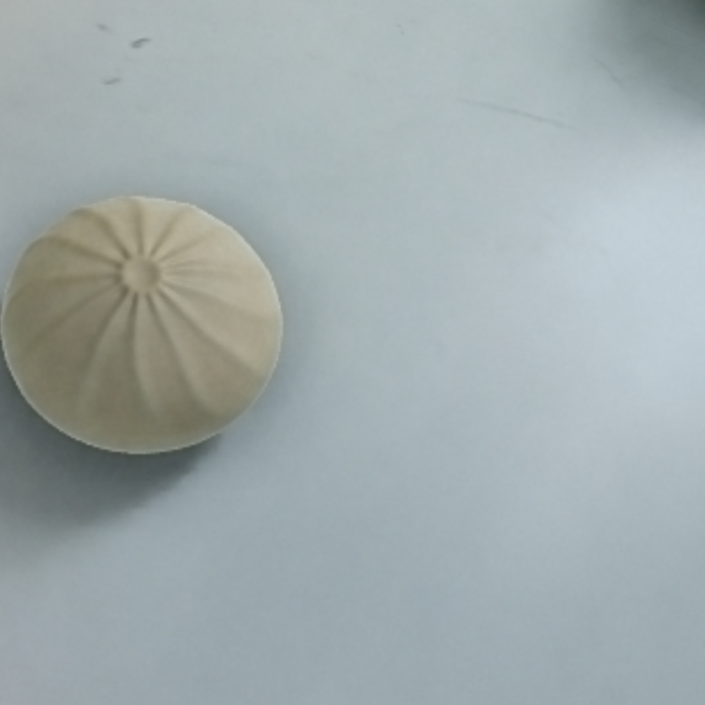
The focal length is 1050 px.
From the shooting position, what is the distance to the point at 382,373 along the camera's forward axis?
237 mm

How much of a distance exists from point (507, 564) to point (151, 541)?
7.3cm

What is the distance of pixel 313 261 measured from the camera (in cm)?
24.5

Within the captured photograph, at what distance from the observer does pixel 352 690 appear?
0.208 metres

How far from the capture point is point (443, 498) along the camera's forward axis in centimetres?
22.7

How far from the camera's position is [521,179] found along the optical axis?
26.5 cm

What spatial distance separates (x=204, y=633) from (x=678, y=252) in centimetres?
14.9

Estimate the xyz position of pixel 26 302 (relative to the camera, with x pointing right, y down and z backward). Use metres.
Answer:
(-0.058, -0.009, -0.199)

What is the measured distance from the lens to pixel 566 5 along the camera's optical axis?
0.293m

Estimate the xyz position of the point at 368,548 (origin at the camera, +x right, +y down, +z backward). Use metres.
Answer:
(0.004, 0.040, -0.220)

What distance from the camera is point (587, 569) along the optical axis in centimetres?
22.6

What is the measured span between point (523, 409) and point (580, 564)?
0.037 m

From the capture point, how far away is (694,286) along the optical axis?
0.261 metres

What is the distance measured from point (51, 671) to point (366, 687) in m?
0.058
